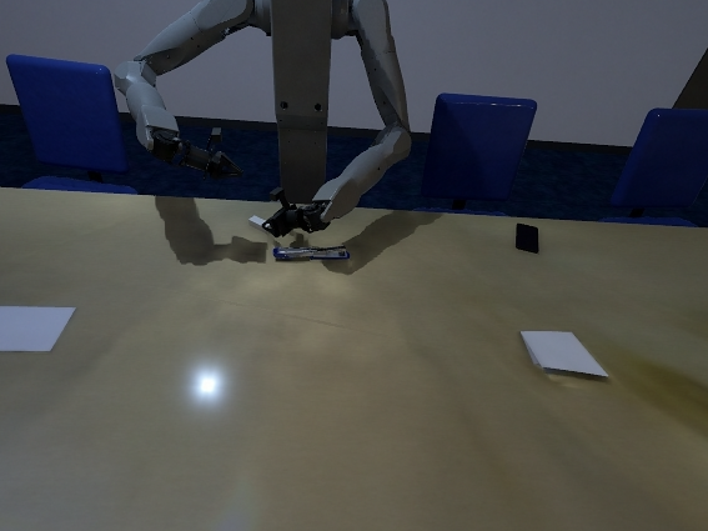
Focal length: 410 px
the white paper sheet at (33, 331) range from camera: 100.4 cm.
distance from camera to the folded white paper at (580, 359): 106.6 cm.
depth excess of the blue chair at (471, 148) over the black phone at (526, 233): 41.9 cm.
point-to-point distance the black phone at (526, 233)–the blue chair at (471, 148): 59.8 cm.
range to point (683, 337): 117.3 cm.
sensor-to-point (637, 312) distance: 123.4 cm.
distance camera to point (196, 311): 109.8 cm.
